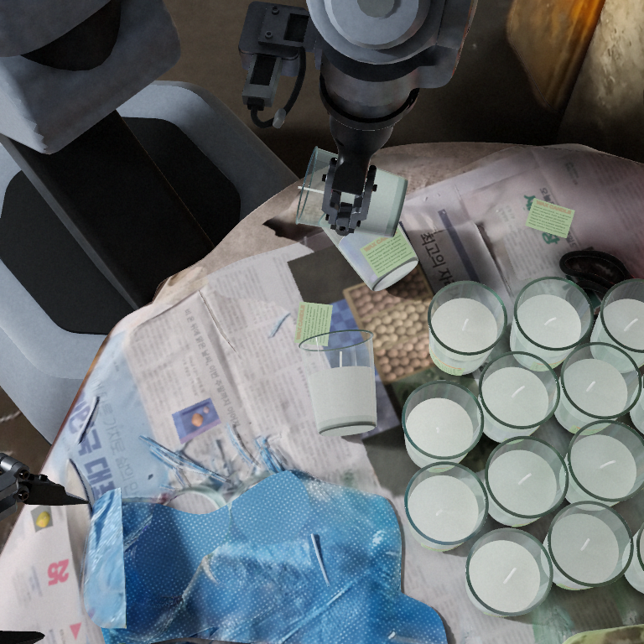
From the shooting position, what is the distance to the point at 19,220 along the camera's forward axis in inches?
60.98

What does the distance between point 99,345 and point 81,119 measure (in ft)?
1.69

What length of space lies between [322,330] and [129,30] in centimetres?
32.7

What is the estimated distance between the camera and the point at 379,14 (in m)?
0.66

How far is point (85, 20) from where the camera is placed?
3.127 feet

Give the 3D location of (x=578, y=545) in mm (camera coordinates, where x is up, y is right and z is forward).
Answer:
(-188, 216, 938)

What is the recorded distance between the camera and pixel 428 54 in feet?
2.41

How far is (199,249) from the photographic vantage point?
57.19 inches

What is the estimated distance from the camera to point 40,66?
3.213 feet

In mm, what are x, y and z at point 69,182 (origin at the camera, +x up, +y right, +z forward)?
(173, -312, 1378)

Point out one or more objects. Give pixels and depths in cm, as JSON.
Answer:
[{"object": "glass candle", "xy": [342, 366], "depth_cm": 98.5}, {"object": "blue mesh bag", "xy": [227, 563], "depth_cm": 98.6}]

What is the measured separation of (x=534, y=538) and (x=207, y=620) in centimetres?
29.0

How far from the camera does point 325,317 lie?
1.07m

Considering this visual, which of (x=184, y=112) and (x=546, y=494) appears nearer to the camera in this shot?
(x=546, y=494)

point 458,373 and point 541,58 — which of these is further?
point 541,58

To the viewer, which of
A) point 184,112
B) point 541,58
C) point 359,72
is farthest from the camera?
point 541,58

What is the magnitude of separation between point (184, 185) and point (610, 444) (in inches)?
31.54

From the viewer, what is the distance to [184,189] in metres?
1.56
